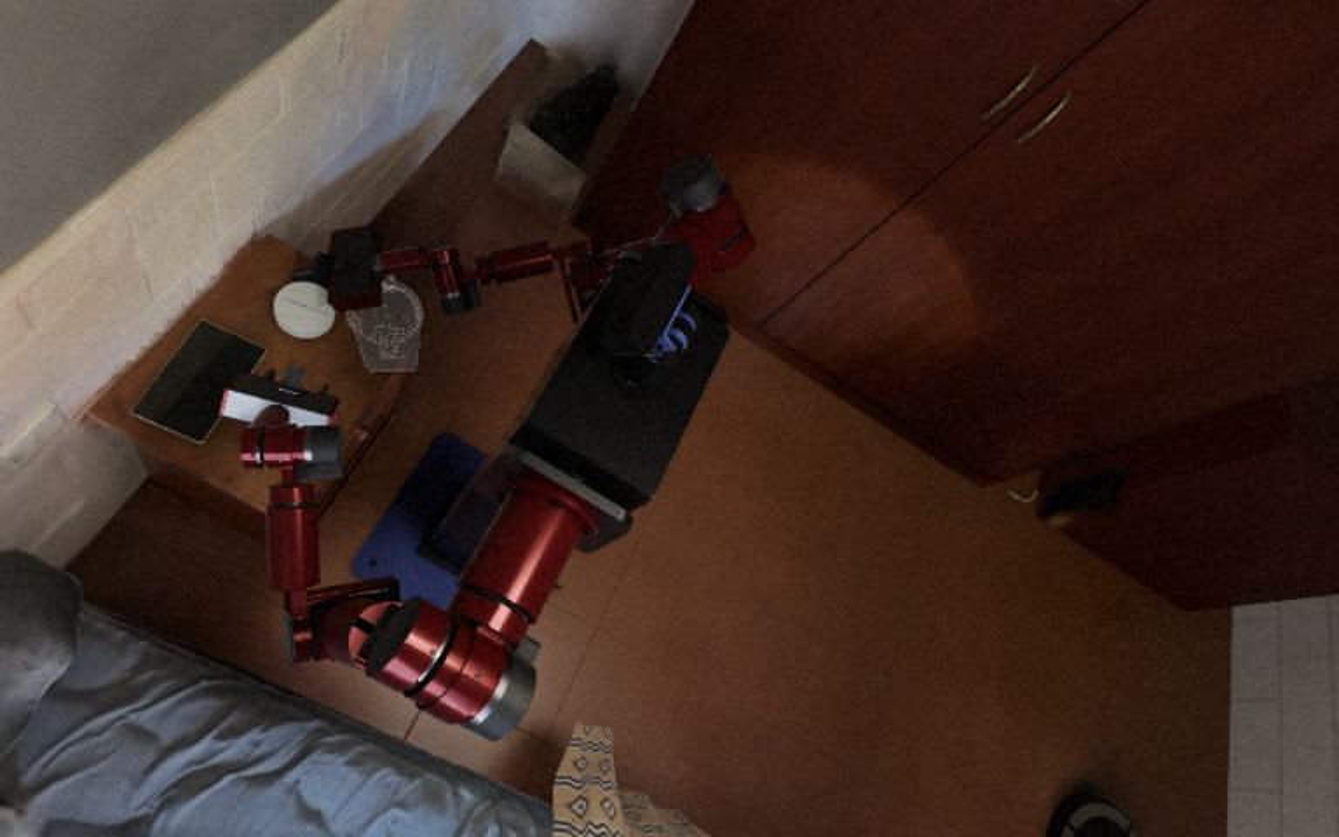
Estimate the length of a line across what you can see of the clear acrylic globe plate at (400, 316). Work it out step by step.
Actual size ≈ 13.7 cm
Edge pixels: (357, 340), (423, 313)
Apparent size = √((423 - 357)² + (340 - 313)²) = 71 px
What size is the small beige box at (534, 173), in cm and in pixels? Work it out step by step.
Actual size ≈ 25.4 cm
Edge pixels: (502, 148), (573, 202)
Apparent size = √((573 - 502)² + (202 - 148)²) = 89 px
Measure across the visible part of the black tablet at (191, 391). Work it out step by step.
Actual size ≈ 20.1 cm
Edge pixels: (165, 429), (232, 333)
Apparent size = √((232 - 165)² + (429 - 333)²) = 117 px
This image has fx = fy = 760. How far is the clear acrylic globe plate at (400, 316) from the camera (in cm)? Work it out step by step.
Distance from the camera = focal length · actual size / apparent size = 760 · 13.7 / 71 = 146.6 cm
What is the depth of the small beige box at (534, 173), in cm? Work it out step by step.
Distance from the camera = focal length · actual size / apparent size = 760 · 25.4 / 89 = 216.9 cm
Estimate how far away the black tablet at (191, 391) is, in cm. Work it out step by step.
Distance from the camera = focal length · actual size / apparent size = 760 · 20.1 / 117 = 130.6 cm
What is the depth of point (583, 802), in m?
1.400
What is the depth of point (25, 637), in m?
1.002
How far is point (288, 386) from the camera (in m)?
1.198
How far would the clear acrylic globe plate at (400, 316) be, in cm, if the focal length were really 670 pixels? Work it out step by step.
Distance from the camera = focal length · actual size / apparent size = 670 · 13.7 / 71 = 129.3 cm
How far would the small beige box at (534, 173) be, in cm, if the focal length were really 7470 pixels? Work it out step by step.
Distance from the camera = focal length · actual size / apparent size = 7470 · 25.4 / 89 = 2131.9 cm
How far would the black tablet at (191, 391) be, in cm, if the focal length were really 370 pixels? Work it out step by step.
Distance from the camera = focal length · actual size / apparent size = 370 · 20.1 / 117 = 63.6 cm
